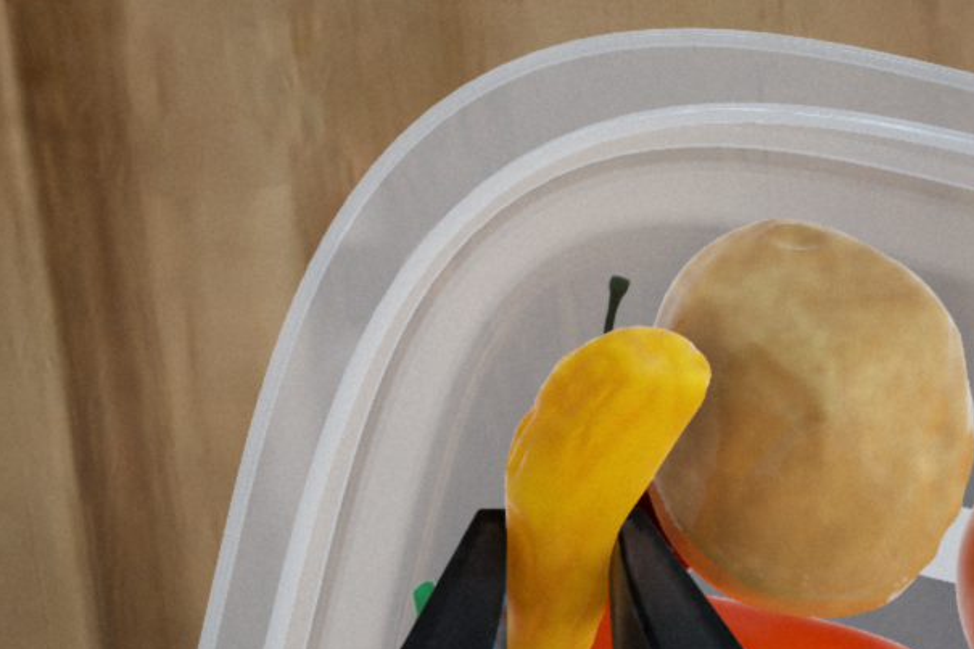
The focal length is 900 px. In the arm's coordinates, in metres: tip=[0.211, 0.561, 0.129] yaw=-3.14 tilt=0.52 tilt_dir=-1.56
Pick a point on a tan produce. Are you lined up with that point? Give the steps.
Tan produce: at (780, 322)
Going straight down, the gripper lands at: (545, 457)
Gap right in the picture ≈ 0.028 m
Gap up in the picture ≈ 0.027 m
Picture right, in the arm's axes = (cos(yaw), sin(yaw)) = (cos(-3.14), sin(-3.14)) = (-1.000, -0.002)
Picture up, in the arm's axes = (-sin(yaw), cos(yaw)) = (0.002, -1.000)
Move = gap right * picture right + gap up * picture up = 0.028 * (-1.000, -0.002) + 0.027 * (0.002, -1.000) = (-0.028, -0.027) m
Goal = tip + move = (0.211, 0.561) + (-0.028, -0.027) = (0.183, 0.534) m
Distance to move = sqrt((-0.028)^2 + (-0.027)^2) = 0.039 m
Lined up (within 0.02 m)? 0.039 >= 0.02, so no
